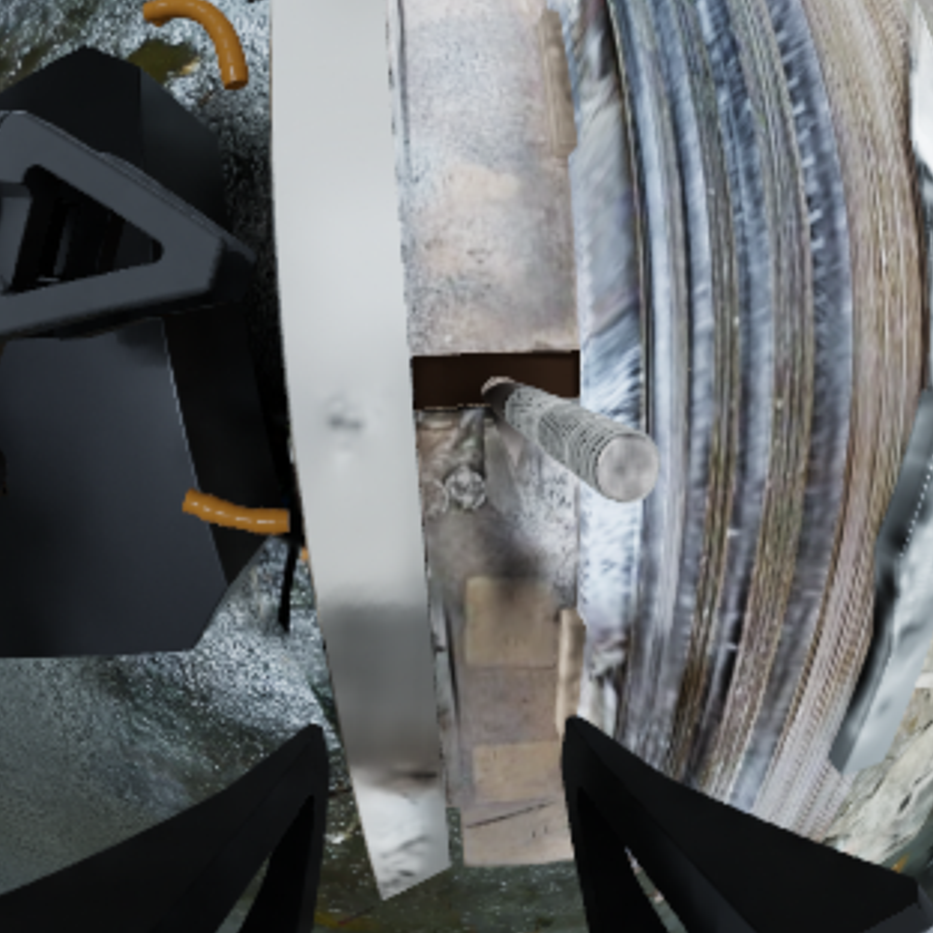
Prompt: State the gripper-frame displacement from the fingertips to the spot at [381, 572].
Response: 1.8 cm left, 1.0 cm up, 6.3 cm forward.

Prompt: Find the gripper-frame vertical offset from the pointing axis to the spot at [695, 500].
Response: 4.7 cm up.

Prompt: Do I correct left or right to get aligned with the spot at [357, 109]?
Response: Left.

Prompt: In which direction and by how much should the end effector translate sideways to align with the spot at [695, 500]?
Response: 5.2 cm right.

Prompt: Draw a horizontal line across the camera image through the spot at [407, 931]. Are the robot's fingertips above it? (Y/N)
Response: Y.

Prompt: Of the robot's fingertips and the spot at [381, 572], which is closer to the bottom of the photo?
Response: The robot's fingertips.

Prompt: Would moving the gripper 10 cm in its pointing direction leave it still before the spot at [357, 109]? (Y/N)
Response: N.

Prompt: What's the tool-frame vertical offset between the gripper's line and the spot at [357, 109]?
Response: 14.5 cm up.

